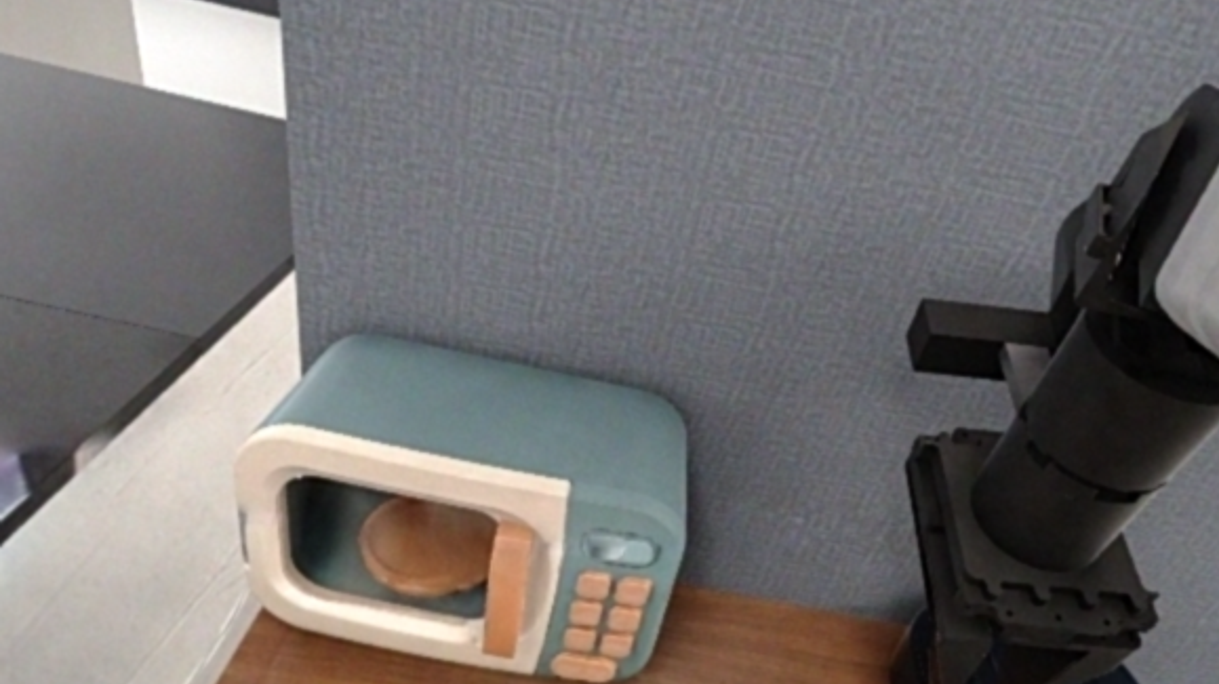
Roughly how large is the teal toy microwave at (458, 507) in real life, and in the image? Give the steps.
Physical size ≈ 23.2 cm
Endpoints: (234, 460), (681, 554)
Size in pixels = √((681 − 234)² + (554 − 460)²) = 457 px
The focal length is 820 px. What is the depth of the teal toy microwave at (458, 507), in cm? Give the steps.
Distance from the camera = focal length × physical size ÷ size in pixels = 820 × 23.2 ÷ 457 = 41.6 cm
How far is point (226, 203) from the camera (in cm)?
78.9
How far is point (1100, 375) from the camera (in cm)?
27.0
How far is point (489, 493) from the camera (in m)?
0.410
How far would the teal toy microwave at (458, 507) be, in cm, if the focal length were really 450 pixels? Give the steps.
Distance from the camera = focal length × physical size ÷ size in pixels = 450 × 23.2 ÷ 457 = 22.8 cm
